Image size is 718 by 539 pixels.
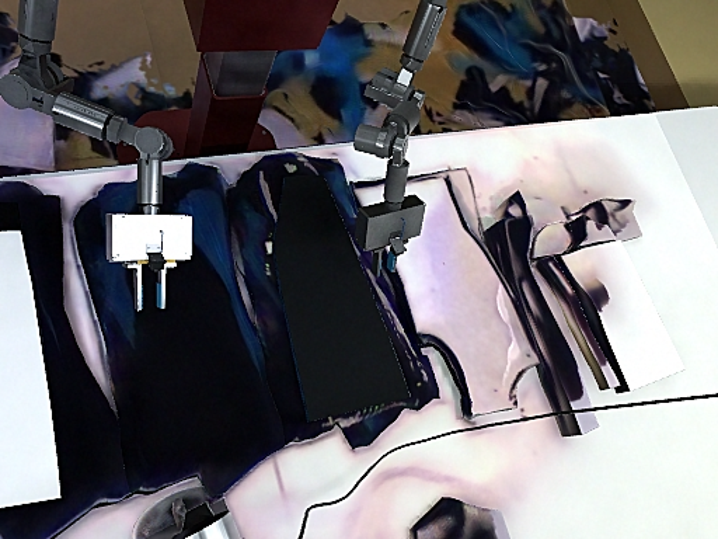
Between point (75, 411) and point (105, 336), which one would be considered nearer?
point (75, 411)

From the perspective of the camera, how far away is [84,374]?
44.61 inches

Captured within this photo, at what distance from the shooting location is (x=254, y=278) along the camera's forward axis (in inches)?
51.75

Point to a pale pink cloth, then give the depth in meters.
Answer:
(469, 207), 1.595 meters

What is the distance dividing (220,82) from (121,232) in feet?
1.561

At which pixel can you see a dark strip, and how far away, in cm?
[515,264], 152.8 cm

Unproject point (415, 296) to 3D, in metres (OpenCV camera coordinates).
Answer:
(0.140, 0.067, 1.414)

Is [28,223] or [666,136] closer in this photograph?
[28,223]

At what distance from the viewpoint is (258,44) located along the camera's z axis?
118.2cm

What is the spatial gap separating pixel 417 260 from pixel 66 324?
0.801 metres

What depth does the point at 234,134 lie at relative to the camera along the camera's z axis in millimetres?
1530

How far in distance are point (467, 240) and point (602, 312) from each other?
17.54 inches

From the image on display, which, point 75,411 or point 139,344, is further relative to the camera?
point 139,344

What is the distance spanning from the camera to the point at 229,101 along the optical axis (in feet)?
4.521

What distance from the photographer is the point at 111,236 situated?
1.020m

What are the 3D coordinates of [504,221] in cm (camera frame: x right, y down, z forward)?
(39.4, -13.1, 156.3)

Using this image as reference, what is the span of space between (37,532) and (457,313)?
0.988 metres

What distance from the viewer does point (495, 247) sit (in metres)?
1.566

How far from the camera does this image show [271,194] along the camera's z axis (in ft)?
4.563
